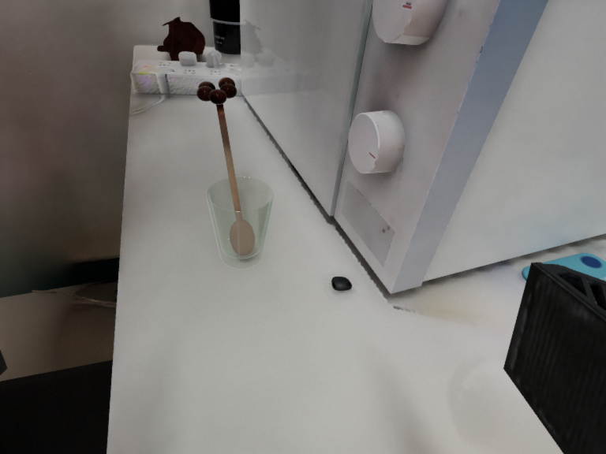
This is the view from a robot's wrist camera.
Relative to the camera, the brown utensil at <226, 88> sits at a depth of 24.5cm.
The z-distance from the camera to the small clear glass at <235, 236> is 24.3cm.
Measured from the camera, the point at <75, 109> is 85.6cm away.
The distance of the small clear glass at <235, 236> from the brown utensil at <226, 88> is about 10.6cm.
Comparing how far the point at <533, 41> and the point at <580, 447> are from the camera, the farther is the point at <533, 41>.
